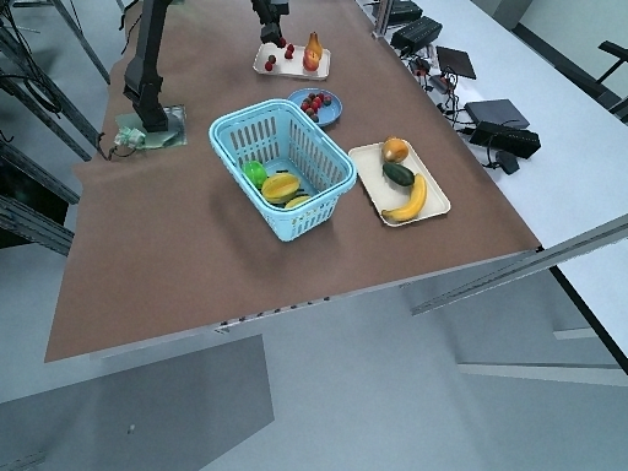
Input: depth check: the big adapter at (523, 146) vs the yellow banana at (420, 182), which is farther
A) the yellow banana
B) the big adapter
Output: B) the big adapter
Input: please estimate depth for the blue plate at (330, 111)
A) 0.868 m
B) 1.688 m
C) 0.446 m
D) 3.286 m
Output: A) 0.868 m
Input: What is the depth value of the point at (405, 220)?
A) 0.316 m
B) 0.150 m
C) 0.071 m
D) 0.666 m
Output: D) 0.666 m
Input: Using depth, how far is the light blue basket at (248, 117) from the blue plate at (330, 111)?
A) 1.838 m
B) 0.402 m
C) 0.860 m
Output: B) 0.402 m
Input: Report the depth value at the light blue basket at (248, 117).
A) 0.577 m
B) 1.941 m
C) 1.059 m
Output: A) 0.577 m
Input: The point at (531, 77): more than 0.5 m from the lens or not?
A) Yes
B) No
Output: A) Yes
